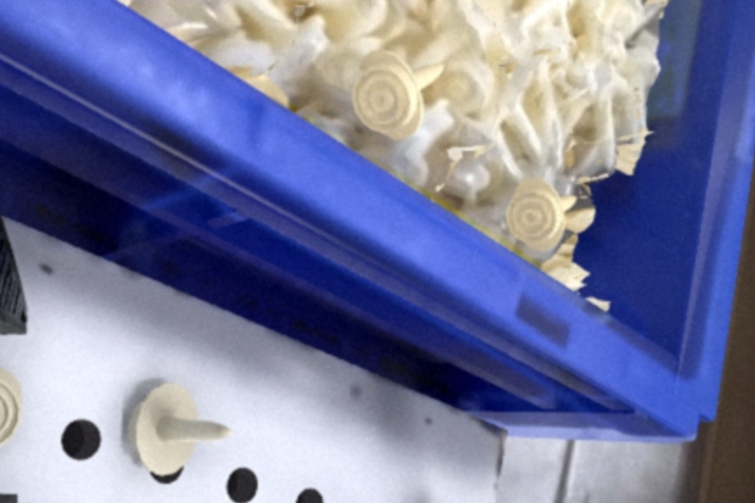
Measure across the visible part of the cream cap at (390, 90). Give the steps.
Physical size ≈ 1.9 cm
Opposite edges: (374, 130), (403, 61)
Size in pixels = √((403 − 374)² + (130 − 61)²) = 75 px
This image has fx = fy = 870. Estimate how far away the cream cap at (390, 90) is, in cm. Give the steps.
Distance from the camera = focal length × physical size / size in pixels = 870 × 1.9 / 75 = 22.0 cm
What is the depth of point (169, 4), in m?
0.190
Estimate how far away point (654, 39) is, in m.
0.330
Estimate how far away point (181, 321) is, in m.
0.235
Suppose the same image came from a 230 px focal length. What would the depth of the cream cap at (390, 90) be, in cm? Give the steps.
Distance from the camera = focal length × physical size / size in pixels = 230 × 1.9 / 75 = 5.8 cm
